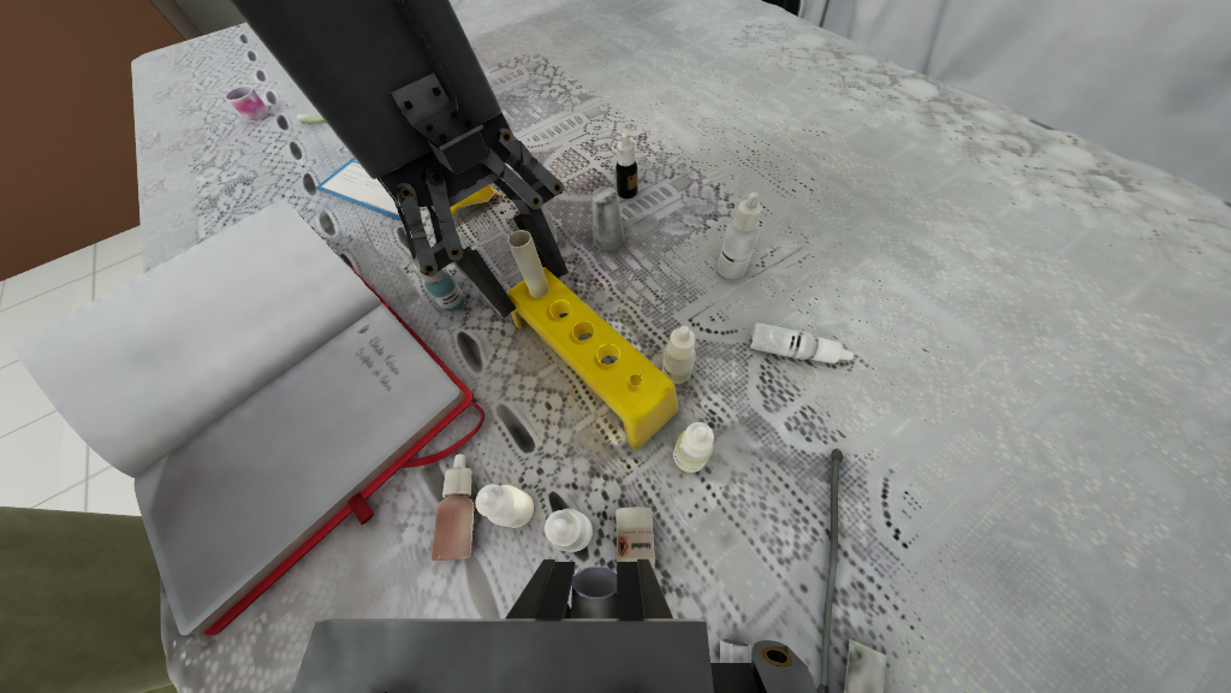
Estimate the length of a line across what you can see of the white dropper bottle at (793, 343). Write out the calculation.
Physical size ≈ 5.0 cm
Edges: (751, 335), (817, 348)
Size in pixels = √((817 - 751)² + (348 - 335)²) = 67 px
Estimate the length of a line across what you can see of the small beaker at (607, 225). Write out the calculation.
Physical size ≈ 5.8 cm
Edges: (606, 186), (608, 248)
Size in pixels = √((608 - 606)² + (248 - 186)²) = 62 px
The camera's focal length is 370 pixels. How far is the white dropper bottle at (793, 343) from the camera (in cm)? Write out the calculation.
Distance = focal length × physical size / size in pixels = 370 × 5.0 / 67 = 27.6 cm
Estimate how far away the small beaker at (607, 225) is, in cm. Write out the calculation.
Distance = focal length × physical size / size in pixels = 370 × 5.8 / 62 = 34.6 cm
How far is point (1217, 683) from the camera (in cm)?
19.9
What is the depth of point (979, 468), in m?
0.259
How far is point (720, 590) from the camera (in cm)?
23.4
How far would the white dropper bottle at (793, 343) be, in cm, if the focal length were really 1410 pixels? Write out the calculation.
Distance = focal length × physical size / size in pixels = 1410 × 5.0 / 67 = 105.2 cm
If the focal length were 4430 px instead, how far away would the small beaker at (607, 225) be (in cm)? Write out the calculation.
Distance = focal length × physical size / size in pixels = 4430 × 5.8 / 62 = 414.4 cm
